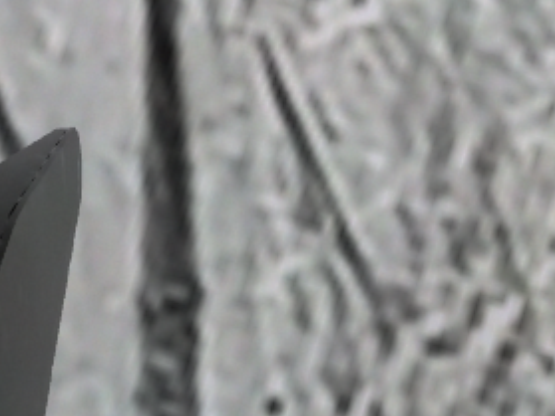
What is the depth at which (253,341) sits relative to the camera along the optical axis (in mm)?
201

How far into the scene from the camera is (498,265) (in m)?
0.20

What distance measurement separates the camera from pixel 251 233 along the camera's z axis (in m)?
0.20

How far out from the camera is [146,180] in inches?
8.00

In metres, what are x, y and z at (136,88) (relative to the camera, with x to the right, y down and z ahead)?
(-0.023, -0.019, 0.205)

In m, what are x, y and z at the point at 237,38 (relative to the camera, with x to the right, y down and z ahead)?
(-0.007, -0.028, 0.206)

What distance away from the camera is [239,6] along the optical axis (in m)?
0.21

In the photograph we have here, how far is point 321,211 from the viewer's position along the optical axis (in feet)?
0.67

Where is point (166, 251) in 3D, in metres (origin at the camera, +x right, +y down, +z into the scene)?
(-0.018, 0.007, 0.202)

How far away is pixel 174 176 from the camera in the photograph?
0.667 ft

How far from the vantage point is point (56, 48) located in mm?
205

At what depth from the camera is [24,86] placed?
204 mm

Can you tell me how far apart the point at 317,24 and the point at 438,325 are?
0.05 meters
